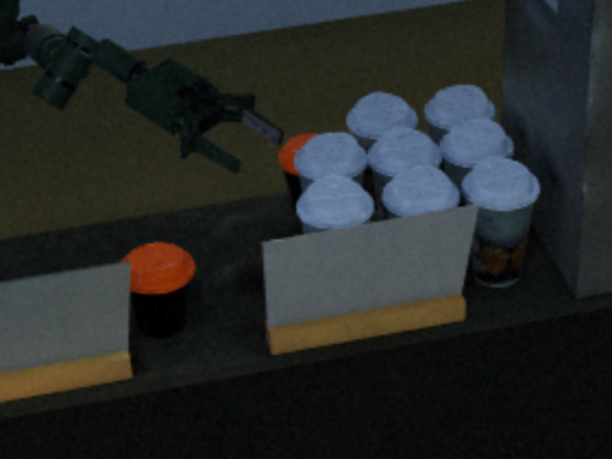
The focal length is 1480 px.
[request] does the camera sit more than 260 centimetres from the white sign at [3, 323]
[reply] no
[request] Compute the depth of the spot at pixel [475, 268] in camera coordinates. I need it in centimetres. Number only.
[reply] 187
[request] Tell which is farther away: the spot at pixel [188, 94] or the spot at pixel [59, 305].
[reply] spot at pixel [188, 94]
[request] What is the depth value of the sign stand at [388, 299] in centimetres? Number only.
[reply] 178
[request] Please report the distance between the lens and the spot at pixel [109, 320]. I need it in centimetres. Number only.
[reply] 171
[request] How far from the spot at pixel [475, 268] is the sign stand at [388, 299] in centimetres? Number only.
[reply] 15
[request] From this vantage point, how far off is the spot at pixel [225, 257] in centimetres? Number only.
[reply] 194
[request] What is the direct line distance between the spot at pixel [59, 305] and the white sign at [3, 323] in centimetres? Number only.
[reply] 7
